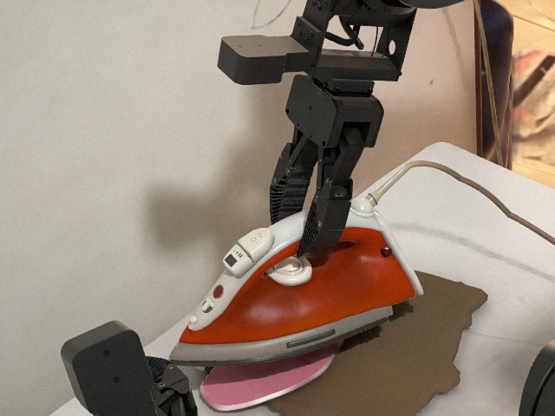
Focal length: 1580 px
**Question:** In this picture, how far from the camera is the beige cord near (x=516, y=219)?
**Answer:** 1.58 metres

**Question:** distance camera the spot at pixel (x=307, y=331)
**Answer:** 1.52 metres

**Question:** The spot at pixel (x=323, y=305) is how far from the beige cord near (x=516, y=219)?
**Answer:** 0.22 metres

